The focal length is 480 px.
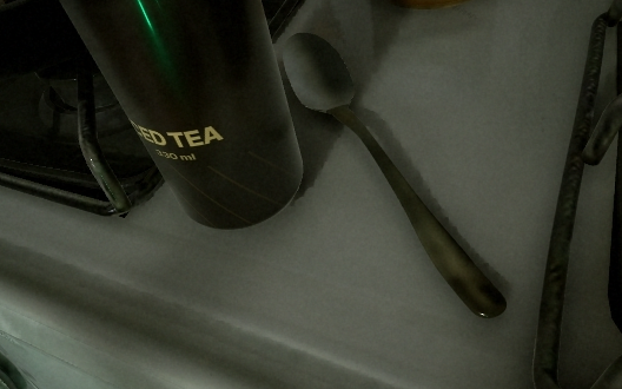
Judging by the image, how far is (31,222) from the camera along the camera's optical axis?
8.86 inches

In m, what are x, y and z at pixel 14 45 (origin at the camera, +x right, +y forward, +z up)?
(-0.123, 0.199, 0.062)

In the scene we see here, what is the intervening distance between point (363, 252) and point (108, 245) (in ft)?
0.359

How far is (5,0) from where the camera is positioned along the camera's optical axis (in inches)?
11.26

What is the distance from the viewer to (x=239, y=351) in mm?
160

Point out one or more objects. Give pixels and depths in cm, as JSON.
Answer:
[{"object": "steel spoon", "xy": [323, 88], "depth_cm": 24.7}, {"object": "drink can", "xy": [160, 54], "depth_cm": 13.1}, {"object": "grate", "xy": [104, 209], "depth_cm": 21.6}]

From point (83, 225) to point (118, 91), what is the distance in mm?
95

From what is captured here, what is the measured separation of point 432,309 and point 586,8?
0.658 feet

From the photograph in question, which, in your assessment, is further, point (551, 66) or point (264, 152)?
point (551, 66)

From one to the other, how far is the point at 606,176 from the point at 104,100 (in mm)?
269

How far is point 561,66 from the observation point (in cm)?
23.5

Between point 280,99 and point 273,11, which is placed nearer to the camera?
point 280,99

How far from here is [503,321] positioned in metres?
0.160

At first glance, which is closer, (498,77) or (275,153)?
(275,153)

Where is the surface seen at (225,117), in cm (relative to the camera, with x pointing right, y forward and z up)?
(-2.7, 15.2, 2.4)

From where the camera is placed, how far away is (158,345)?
0.526 ft

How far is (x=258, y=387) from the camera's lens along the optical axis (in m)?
0.147

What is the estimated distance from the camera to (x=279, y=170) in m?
0.182
